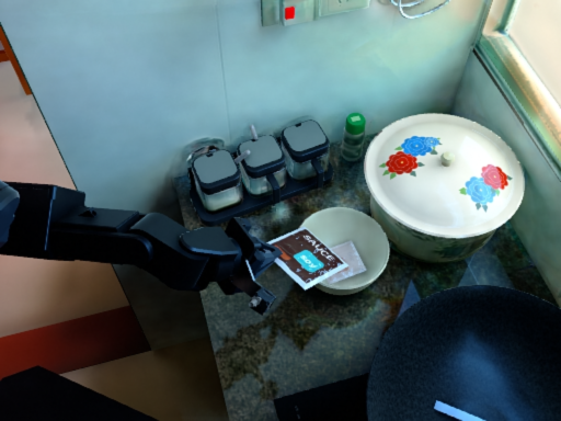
From the lens, the sauce packet at pixel (x=305, y=248) is about 101 cm away.
A string stretched from the sauce packet at pixel (x=305, y=248) to the spice box at pixel (x=312, y=146) would measure 22 cm.
Judging by eye, the spice box at pixel (x=312, y=146) is 114 cm from the camera.
The distance from the camera to the white bowl at pixel (x=346, y=224) is 111 cm.
